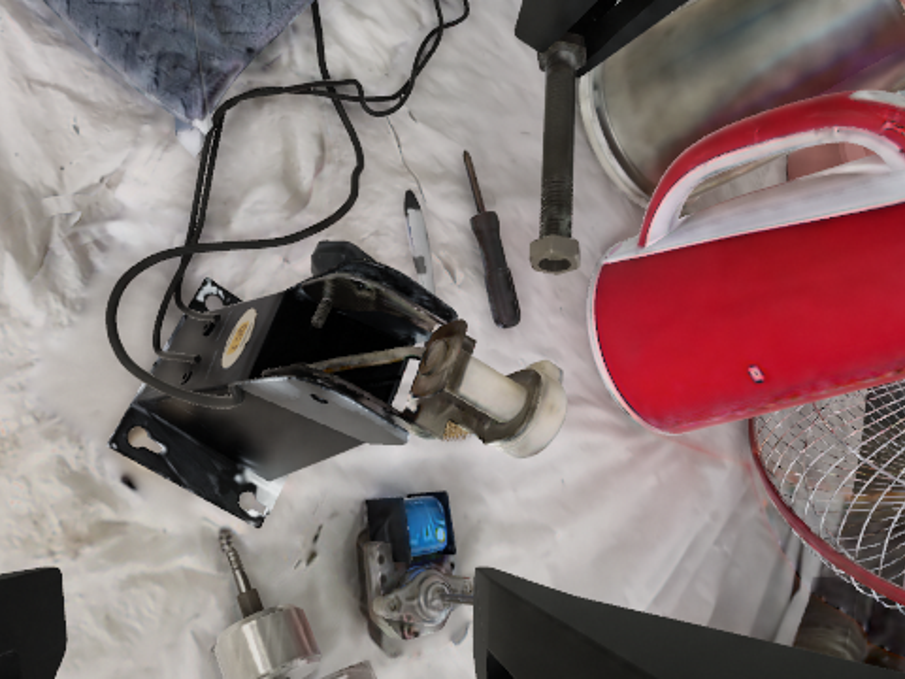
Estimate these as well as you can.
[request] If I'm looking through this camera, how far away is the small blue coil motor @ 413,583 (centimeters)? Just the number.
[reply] 41.5
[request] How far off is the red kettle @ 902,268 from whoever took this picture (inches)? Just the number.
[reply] 16.9
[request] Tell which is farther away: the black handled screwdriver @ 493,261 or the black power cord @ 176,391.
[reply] black handled screwdriver
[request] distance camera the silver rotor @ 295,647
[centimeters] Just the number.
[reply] 34.9
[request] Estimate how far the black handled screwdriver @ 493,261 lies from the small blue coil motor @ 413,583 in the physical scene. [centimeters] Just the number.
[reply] 23.1
